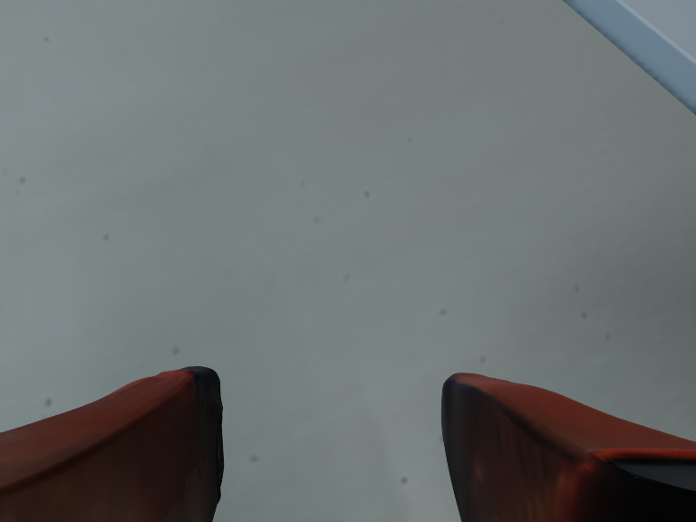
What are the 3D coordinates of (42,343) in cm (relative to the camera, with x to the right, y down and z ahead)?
(-12.9, 3.5, 20.3)

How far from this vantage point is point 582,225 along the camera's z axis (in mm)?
231

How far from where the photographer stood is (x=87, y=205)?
0.236 metres

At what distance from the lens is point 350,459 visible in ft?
0.597

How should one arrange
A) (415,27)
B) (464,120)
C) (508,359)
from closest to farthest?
(508,359)
(464,120)
(415,27)

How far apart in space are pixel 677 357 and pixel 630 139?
0.120 m

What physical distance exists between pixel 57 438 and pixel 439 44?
0.297m

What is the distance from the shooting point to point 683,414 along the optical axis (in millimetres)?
190

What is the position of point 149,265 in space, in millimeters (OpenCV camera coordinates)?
(-91, 2, 221)

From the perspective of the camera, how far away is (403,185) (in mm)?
242

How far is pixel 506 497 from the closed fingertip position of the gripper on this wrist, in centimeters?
3.4

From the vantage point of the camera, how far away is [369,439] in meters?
0.185

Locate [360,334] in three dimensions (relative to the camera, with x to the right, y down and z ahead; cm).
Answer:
(0.5, 3.1, 20.5)

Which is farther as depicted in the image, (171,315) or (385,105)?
(385,105)

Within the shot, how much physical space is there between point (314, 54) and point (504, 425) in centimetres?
27.1

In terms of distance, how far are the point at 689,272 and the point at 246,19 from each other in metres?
0.281

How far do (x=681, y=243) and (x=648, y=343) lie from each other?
0.057 meters

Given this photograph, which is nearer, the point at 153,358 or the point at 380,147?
the point at 153,358

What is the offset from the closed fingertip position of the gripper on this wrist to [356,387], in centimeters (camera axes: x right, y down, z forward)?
(0.5, 2.4, 10.9)

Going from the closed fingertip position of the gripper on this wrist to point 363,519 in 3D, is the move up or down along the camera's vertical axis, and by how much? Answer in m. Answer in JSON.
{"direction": "down", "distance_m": 0.066}

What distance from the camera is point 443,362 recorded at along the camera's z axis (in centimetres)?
19.9

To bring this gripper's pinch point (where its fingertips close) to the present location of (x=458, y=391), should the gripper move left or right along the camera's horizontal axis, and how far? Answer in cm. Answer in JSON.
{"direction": "right", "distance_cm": 1.9}

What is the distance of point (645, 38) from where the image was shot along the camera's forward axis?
295 mm

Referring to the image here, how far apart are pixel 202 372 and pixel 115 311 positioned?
154 millimetres

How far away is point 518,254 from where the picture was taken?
0.223m

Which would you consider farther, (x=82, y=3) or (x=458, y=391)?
(x=82, y=3)

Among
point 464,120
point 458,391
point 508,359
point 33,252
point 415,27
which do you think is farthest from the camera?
point 415,27
